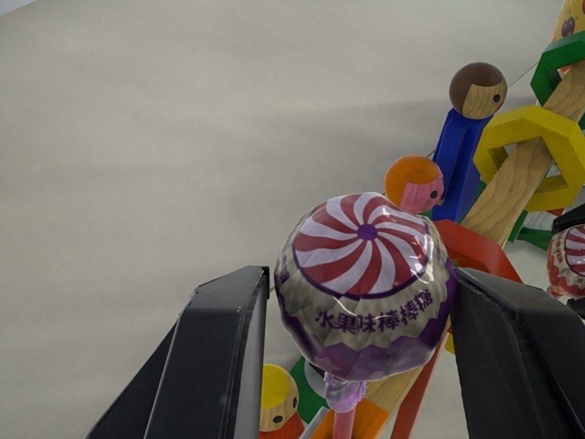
nearer of the purple lollipop @ column 355, row 277 and point column 475, row 219 ... purple lollipop @ column 355, row 277
measured depth of point column 427, row 56 (centimetres) ... 61.1
viewer distance to point column 453, row 340 (centimetres) ... 9.8
depth reading for point column 308, row 235 (centimetres) ... 8.9
